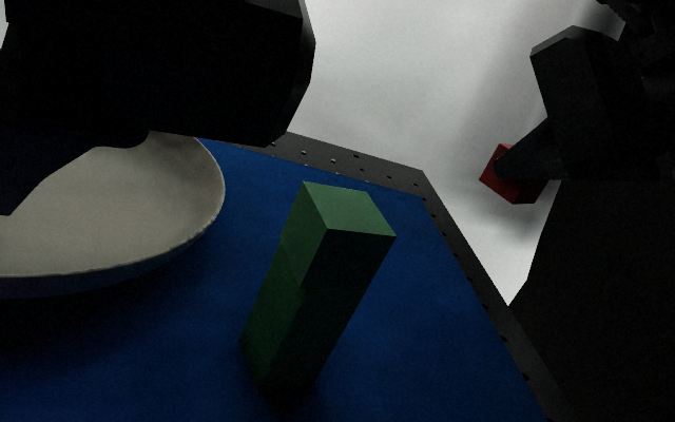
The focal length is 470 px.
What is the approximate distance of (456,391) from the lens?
237 millimetres

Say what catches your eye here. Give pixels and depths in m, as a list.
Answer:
- green block [287, 344]: 0.184 m
- green cube [329, 248]: 0.161 m

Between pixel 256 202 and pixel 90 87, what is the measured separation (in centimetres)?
22.8

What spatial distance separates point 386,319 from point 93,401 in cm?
15.1

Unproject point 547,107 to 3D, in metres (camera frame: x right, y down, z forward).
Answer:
(0.090, -0.044, 0.201)

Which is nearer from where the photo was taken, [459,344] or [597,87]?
[597,87]

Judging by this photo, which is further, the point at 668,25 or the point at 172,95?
the point at 668,25

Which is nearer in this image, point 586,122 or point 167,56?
point 167,56

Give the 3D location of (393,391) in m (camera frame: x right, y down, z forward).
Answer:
(0.027, 0.085, 0.222)

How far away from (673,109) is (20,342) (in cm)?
29.7

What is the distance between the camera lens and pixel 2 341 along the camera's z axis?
0.575 feet

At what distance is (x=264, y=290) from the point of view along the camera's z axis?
19.6cm

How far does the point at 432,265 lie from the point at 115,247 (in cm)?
20.7

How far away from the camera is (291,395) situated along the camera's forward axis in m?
0.200

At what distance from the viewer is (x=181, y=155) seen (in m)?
0.313

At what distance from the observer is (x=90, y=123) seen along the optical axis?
9.4 centimetres

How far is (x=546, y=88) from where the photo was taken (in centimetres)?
20.1

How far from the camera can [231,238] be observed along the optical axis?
280 mm
